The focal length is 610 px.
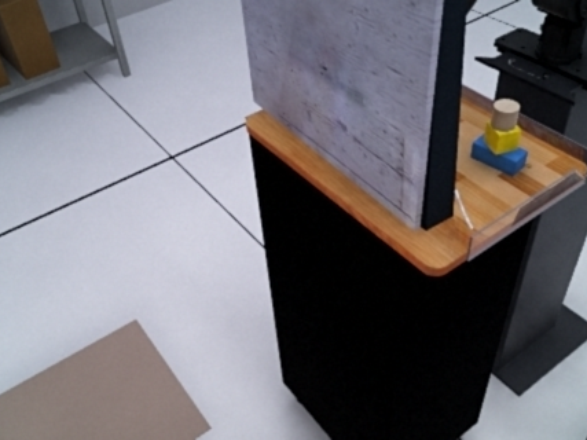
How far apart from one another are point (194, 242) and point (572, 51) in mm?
1184

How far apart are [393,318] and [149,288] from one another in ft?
3.394

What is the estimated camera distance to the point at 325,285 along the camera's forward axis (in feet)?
3.137

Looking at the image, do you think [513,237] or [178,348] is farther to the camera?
[178,348]

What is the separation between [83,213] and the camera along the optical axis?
6.409 feet

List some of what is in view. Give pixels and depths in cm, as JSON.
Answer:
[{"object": "yellow cube block", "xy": [494, 136], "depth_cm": 77.9}, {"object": "beige wooden cylinder", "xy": [502, 112], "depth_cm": 75.2}, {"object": "blue rectangular block", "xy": [512, 164], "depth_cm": 78.3}]

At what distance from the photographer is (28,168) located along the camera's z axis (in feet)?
7.065

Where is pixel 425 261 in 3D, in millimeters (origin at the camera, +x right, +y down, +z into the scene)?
(149, 47, 697)

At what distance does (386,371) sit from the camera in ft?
2.992

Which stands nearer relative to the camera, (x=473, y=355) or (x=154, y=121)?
(x=473, y=355)

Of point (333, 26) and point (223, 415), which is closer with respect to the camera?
point (333, 26)

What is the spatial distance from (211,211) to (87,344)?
1.848 ft

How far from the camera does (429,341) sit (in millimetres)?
916

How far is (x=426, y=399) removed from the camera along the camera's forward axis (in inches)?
40.96

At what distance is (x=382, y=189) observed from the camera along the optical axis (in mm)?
753

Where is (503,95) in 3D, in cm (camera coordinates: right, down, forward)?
(35.4, -20.9, 104.0)

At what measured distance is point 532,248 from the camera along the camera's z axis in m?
1.152

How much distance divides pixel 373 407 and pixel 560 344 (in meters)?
0.675
